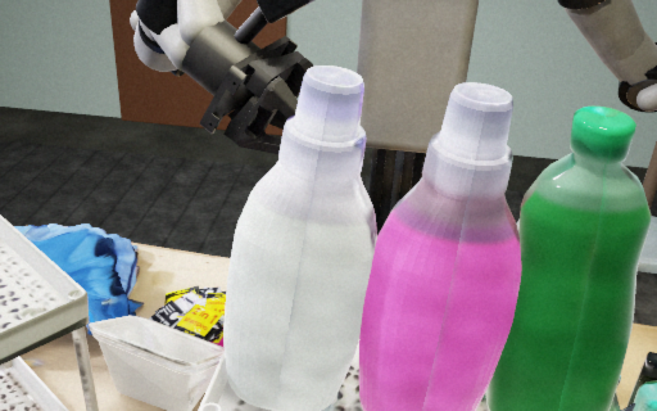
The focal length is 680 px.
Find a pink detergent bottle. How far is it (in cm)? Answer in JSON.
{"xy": [422, 248], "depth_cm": 40.5}
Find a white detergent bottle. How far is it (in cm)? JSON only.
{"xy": [299, 283], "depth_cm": 42.9}
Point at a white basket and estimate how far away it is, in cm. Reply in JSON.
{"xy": [127, 383], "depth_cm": 82.1}
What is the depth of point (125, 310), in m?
0.911
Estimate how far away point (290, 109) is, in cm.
54.1
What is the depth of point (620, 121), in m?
0.393
